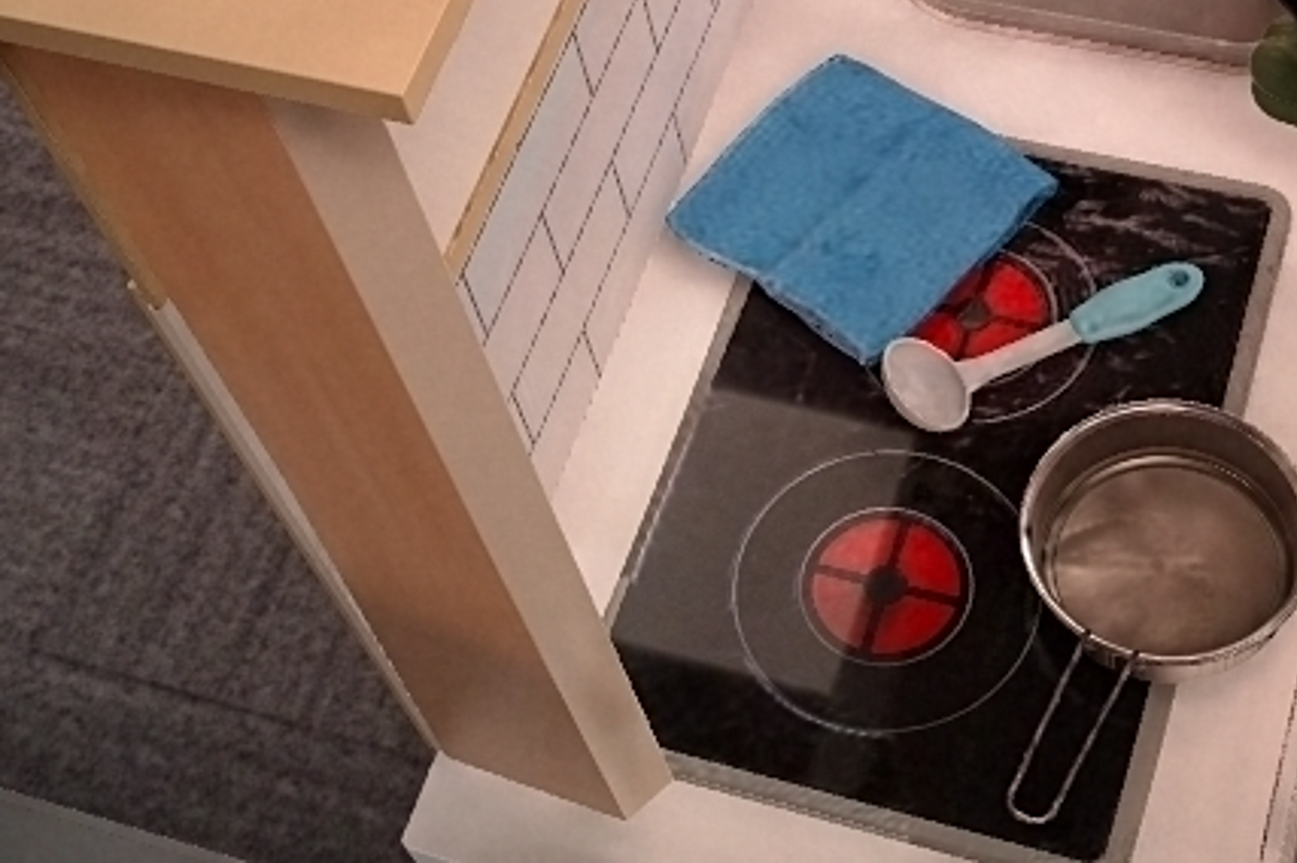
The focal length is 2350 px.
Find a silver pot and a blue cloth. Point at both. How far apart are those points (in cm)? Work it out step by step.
Silver pot: pixel (1131, 530), depth ≈ 81.8 cm
Blue cloth: pixel (888, 232), depth ≈ 89.0 cm
Difference in the image plane ≈ 13.3 cm
Depth difference = 89.0 - 81.8 = 7.2 cm
Straight-line distance = √(difference in the image plane² + depth difference²) = √(13.3² + 7.2²) = 15.1 cm
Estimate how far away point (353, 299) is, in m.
0.510
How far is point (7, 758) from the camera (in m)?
1.532
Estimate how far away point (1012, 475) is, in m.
0.837
